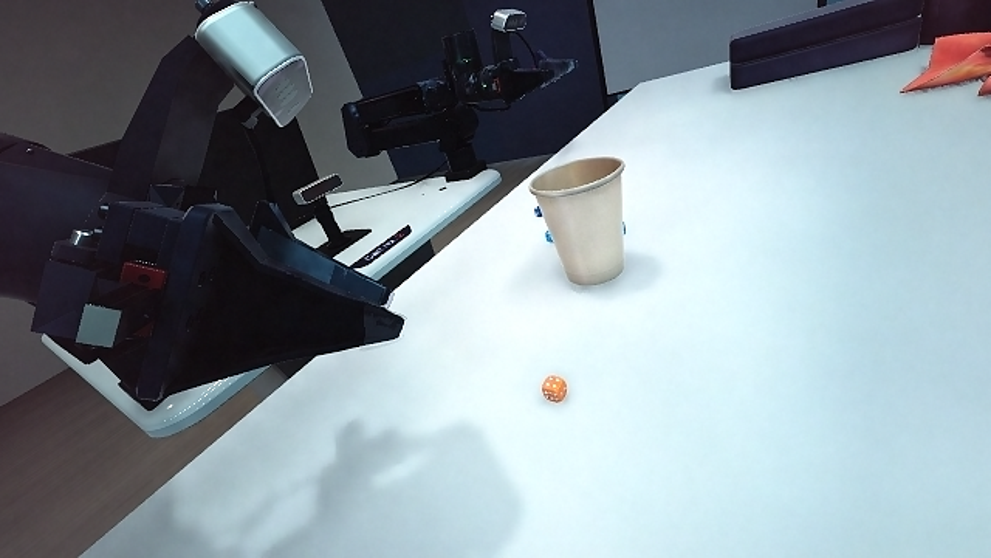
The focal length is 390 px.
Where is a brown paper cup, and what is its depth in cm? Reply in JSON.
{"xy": [593, 231], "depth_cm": 31.3}
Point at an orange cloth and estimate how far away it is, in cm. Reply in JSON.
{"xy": [953, 62], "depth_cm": 51.3}
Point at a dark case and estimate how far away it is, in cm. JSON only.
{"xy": [805, 34], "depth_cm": 68.1}
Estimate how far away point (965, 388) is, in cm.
18.2
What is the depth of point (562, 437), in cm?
22.5
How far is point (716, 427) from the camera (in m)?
0.20
